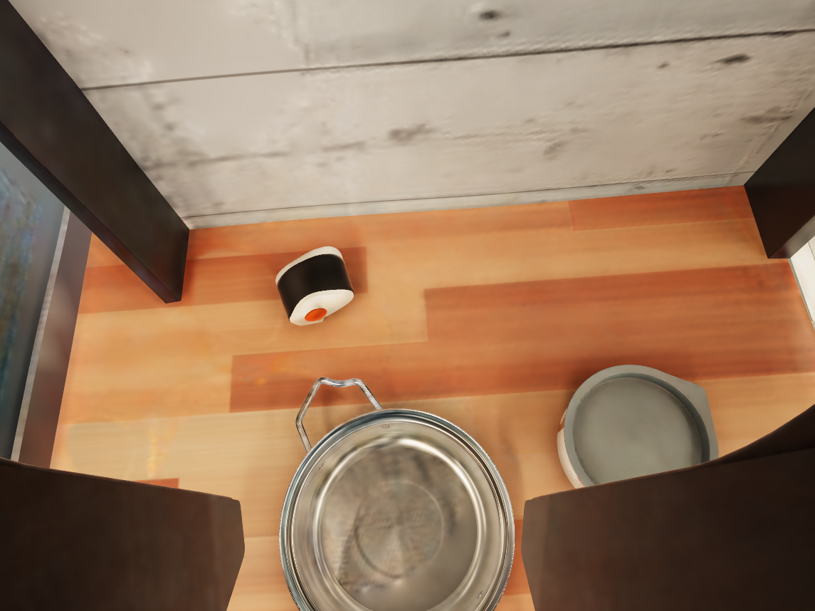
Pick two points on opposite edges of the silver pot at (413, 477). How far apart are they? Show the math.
Real span ~ 9.6 cm
Opposite edges: (285, 493), (508, 493)
Span in the image = 508 - 285 = 223 px
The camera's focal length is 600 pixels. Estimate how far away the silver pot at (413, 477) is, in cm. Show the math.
Distance from the camera = focal length * real span / span in the image = 600 * 9.6 / 223 = 25.8 cm
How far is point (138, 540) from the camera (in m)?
0.07
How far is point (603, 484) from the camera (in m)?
0.07
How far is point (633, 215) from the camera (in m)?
0.34
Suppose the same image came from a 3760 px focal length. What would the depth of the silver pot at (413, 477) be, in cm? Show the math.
Distance from the camera = focal length * real span / span in the image = 3760 * 9.6 / 223 = 161.9 cm
